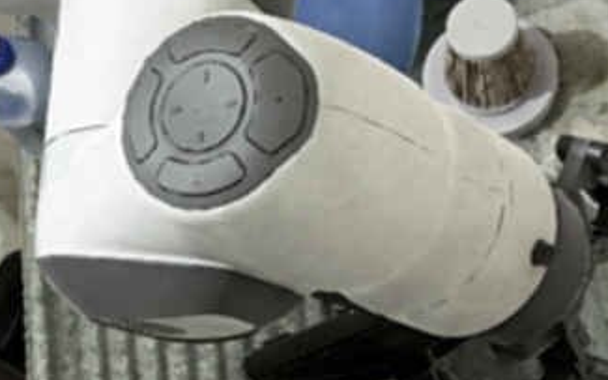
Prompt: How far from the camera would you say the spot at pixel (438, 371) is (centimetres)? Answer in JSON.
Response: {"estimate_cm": 119.3}

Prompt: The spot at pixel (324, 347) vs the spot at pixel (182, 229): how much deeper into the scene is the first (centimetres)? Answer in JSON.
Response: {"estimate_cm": 64.9}

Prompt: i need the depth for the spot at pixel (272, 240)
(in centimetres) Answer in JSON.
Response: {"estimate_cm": 48.3}

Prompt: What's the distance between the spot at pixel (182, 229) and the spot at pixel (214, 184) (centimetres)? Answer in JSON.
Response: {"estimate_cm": 2.8}

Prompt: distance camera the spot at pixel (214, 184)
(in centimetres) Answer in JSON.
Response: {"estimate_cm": 46.7}

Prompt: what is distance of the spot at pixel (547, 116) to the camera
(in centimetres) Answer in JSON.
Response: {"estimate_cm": 108.9}

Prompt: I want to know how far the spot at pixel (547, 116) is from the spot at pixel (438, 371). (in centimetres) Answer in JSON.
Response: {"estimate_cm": 24.3}

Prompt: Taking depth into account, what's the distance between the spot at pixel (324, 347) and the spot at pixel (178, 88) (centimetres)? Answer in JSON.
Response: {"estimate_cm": 67.6}

